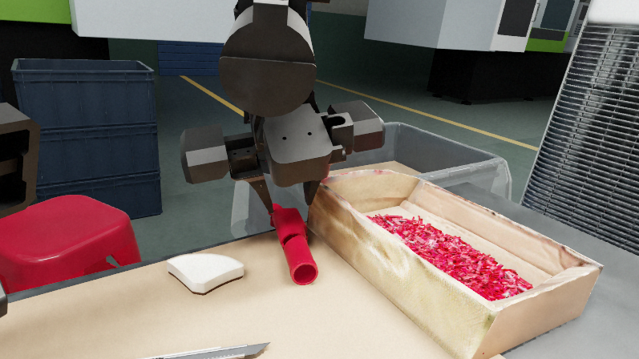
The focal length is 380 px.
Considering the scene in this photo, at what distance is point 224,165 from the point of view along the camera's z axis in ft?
1.059

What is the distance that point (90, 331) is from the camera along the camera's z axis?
0.933ft

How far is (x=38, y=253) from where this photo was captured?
851 mm

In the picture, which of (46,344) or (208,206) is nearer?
(46,344)

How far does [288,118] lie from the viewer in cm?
30.2

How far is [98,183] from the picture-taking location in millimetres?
1760

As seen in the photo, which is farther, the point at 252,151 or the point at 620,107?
the point at 620,107

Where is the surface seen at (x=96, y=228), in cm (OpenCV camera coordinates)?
(-58.5, 12.9, 97.1)

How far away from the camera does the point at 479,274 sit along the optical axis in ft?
1.268

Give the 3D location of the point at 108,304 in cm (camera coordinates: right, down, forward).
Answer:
(-17.7, 10.4, 31.2)

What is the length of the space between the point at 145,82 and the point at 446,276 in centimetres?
175.7

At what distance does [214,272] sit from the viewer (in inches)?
13.54

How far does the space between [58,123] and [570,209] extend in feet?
6.109

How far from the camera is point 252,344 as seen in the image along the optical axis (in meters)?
0.292

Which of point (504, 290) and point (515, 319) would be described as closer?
point (515, 319)

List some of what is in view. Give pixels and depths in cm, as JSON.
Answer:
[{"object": "open rectangular tray", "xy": [462, 327], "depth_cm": 29.4}, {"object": "white fan shaped block", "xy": [210, 268], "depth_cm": 34.9}, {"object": "craft knife", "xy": [214, 353], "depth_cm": 27.3}]

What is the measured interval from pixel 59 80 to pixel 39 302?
1.557 m

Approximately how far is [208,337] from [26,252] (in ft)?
2.667
